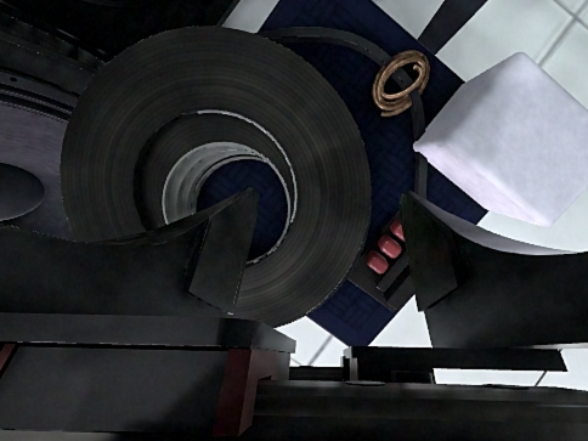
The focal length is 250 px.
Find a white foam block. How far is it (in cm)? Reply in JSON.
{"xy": [495, 125], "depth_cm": 14.7}
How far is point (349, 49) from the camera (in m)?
0.20
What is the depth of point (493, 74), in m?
0.15
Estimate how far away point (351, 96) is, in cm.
20.8
